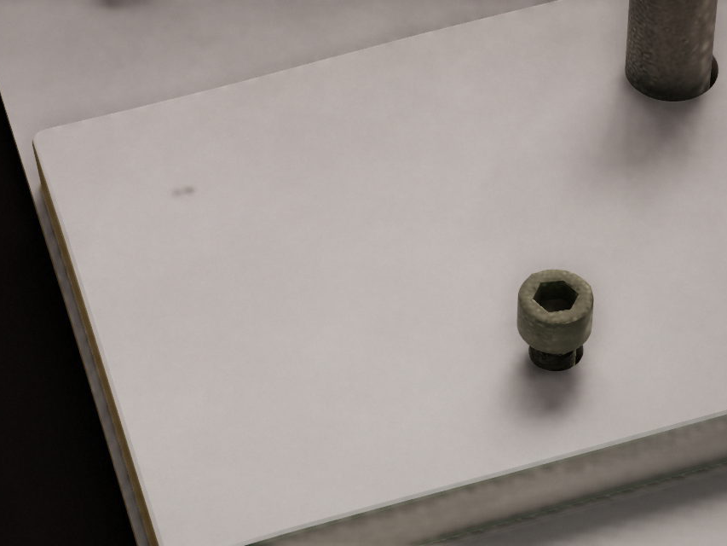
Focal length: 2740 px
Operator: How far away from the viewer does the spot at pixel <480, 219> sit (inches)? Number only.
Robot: 19.4
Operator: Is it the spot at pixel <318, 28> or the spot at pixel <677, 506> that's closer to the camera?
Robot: spot at pixel <677, 506>
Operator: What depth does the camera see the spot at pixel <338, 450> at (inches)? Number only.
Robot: 18.1
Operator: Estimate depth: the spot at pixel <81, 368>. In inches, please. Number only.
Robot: 19.7
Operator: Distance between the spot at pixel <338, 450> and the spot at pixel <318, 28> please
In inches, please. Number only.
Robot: 4.7
